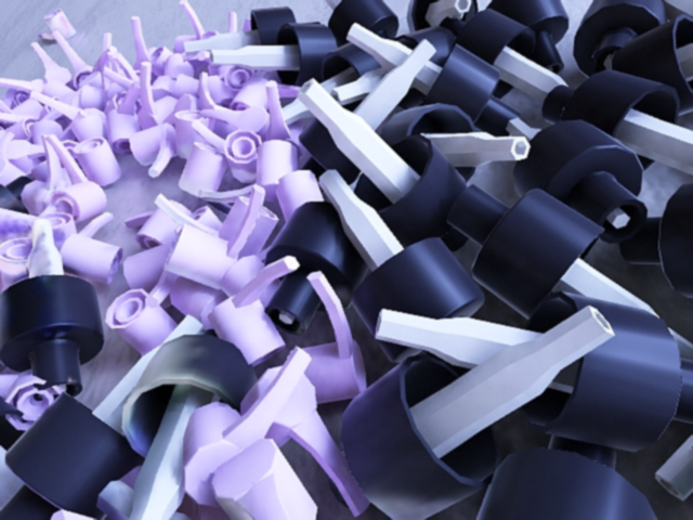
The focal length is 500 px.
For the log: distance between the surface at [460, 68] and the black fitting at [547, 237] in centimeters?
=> 8.6 cm.
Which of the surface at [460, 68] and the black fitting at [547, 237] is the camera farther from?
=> The surface at [460, 68].
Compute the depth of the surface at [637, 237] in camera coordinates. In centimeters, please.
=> 14.0 cm.
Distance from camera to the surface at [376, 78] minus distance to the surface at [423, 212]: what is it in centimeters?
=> 5.0 cm.
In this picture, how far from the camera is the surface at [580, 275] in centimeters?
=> 12.8 cm.
